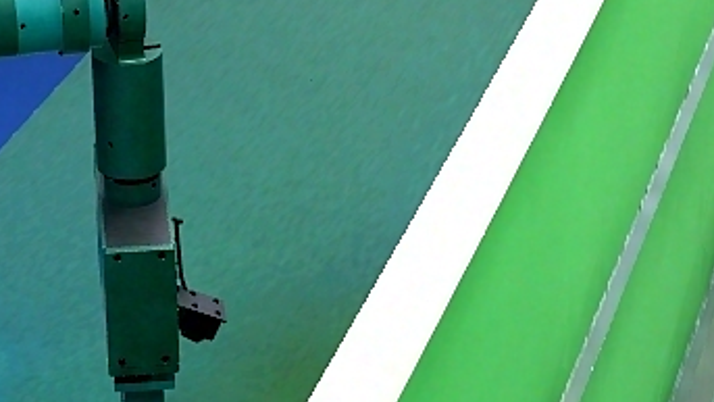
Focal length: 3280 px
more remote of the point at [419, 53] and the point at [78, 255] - the point at [419, 53]
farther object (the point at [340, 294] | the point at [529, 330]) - the point at [340, 294]
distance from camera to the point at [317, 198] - 2.9 meters
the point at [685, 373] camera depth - 2.5 meters
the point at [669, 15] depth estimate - 2.3 meters
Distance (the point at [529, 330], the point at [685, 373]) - 0.7 meters
